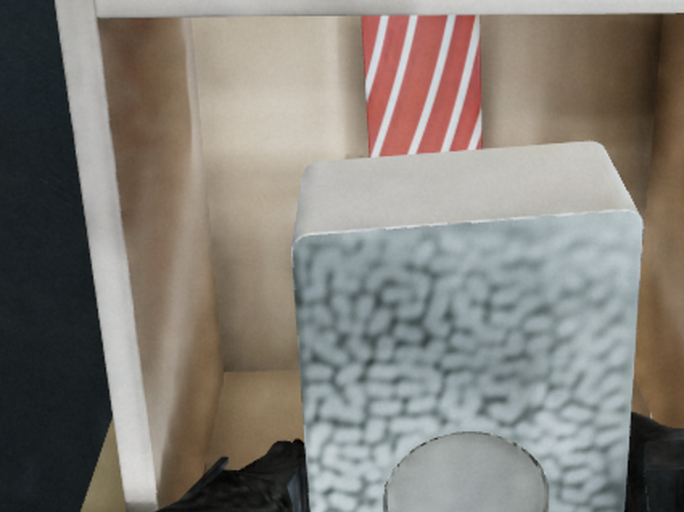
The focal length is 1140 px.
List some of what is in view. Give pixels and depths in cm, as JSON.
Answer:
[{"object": "white block", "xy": [482, 495], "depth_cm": 13.1}]

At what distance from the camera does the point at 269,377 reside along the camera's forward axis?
11.17 inches

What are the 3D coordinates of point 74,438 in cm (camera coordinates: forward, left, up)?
(31.3, 7.1, -4.9)

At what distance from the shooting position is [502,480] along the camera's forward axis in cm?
13.0

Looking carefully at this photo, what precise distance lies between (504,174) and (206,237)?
145 mm

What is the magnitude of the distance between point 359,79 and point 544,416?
140 millimetres

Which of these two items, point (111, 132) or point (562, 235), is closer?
point (562, 235)

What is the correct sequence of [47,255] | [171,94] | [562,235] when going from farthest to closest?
[47,255]
[171,94]
[562,235]

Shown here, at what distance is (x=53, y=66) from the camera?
0.877ft

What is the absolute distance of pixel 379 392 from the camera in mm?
125

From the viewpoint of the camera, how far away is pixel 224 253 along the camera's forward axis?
0.272m

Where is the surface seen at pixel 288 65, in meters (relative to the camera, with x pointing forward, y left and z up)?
(0.251, 0.012, 0.042)

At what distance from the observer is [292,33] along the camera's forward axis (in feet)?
0.814

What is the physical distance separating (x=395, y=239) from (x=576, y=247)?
19mm

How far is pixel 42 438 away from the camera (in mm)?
313

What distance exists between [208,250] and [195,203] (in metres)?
0.020

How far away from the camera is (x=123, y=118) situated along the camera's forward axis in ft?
0.587

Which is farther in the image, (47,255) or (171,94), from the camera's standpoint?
(47,255)
